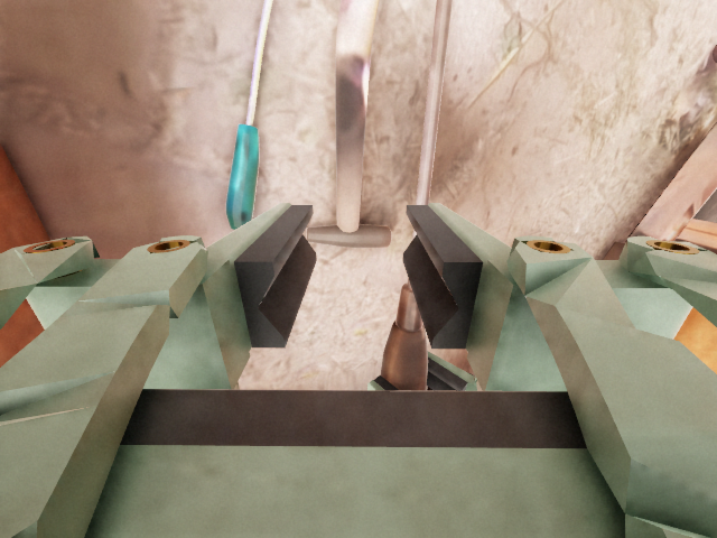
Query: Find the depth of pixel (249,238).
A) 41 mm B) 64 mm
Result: B
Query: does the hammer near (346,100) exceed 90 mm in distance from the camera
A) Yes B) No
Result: A
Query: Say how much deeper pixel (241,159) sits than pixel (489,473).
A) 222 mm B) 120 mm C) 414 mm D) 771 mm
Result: A
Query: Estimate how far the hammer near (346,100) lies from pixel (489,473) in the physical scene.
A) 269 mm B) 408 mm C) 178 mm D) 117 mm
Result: A
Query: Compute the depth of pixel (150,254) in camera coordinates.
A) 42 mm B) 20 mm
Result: A
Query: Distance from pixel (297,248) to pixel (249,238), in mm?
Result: 29 mm
